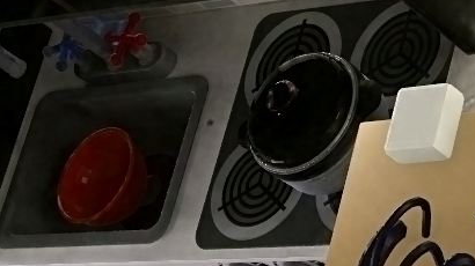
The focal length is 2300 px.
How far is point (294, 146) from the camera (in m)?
2.063
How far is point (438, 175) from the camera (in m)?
1.363
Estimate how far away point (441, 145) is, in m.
1.355
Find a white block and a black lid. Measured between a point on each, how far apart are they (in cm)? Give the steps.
White block: pixel (423, 113), depth ≈ 136.8 cm
Black lid: pixel (321, 103), depth ≈ 206.4 cm
Offset in the image plane ≈ 1.8 cm
Depth offset = 206.4 − 136.8 = 69.6 cm
Total distance = √(offset in the image plane² + depth offset²) = √(1.8² + 69.6²) = 69.6 cm
